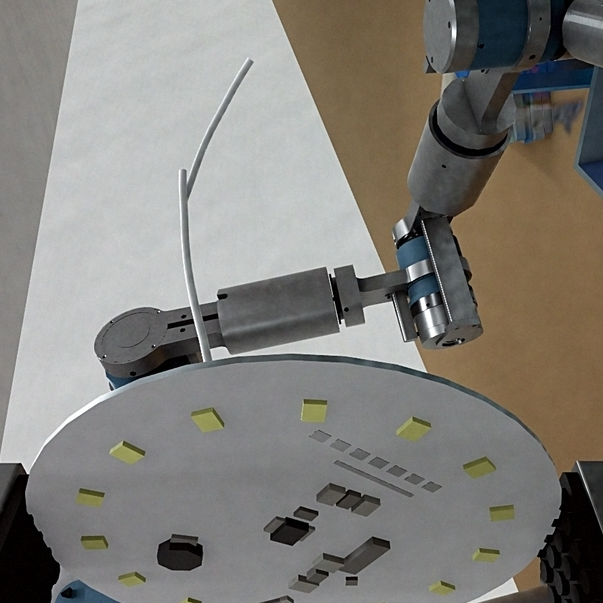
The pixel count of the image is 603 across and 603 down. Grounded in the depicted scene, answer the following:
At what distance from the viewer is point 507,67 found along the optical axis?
1.378 ft

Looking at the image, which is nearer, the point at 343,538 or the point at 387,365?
the point at 387,365

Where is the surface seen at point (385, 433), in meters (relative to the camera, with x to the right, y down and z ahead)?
(0.011, 0.017, 0.079)

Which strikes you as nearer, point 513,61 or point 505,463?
point 505,463

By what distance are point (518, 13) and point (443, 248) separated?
0.920 feet

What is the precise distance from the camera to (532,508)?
92 mm

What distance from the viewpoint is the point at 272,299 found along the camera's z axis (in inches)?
25.56

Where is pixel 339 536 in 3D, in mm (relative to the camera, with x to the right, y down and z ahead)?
(6, 36, 98)

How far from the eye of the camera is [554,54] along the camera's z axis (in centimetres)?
41.9

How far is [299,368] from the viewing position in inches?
2.80

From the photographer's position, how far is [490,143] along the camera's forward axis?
1.618 ft

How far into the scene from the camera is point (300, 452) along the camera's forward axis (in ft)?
0.270

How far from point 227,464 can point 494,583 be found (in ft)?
0.183

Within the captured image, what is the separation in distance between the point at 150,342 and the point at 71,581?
257 mm

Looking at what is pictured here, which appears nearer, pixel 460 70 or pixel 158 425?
pixel 158 425

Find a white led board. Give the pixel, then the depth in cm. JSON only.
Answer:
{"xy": [414, 459], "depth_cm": 8.3}

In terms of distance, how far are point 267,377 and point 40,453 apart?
3.3 cm

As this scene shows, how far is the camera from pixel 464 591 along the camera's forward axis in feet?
0.363
